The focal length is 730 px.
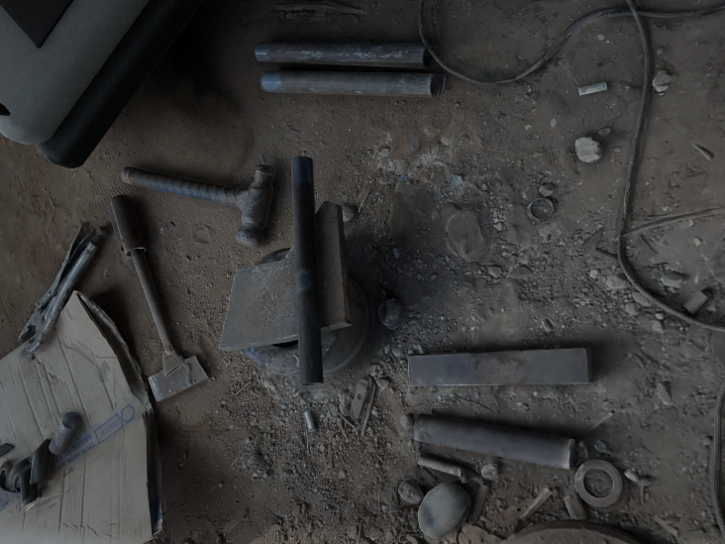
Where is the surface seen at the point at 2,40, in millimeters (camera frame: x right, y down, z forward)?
(-506, -326, 1030)

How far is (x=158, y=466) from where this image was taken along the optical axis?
104.0 centimetres

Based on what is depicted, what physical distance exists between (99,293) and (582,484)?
2.583 ft

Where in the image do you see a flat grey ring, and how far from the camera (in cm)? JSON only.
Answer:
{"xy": [599, 477], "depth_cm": 81.3}

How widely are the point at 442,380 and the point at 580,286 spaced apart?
0.658 feet

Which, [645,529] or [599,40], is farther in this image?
[599,40]

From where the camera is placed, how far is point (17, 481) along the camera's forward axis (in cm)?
118.4

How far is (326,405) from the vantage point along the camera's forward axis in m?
0.99

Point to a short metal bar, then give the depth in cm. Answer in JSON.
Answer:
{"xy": [71, 423], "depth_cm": 113.9}

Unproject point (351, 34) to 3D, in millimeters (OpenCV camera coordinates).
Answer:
(-16, -340, 1044)

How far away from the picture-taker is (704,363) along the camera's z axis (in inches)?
31.48

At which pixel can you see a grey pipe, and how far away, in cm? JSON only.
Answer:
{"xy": [398, 85], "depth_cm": 96.0}

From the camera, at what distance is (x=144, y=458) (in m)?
1.05

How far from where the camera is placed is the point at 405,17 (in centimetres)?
100.9

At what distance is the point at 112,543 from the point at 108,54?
678 mm

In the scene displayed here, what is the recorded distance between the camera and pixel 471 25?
959mm

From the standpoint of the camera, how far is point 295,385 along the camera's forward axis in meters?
1.01

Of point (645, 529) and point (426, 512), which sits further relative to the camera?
point (426, 512)

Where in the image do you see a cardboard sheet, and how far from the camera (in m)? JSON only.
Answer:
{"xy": [114, 462], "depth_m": 1.088}

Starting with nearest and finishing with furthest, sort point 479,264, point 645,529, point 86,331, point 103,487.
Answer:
point 645,529, point 479,264, point 103,487, point 86,331

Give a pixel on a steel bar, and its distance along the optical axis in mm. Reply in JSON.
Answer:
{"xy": [462, 370], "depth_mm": 883}

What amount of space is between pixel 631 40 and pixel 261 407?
0.68 m
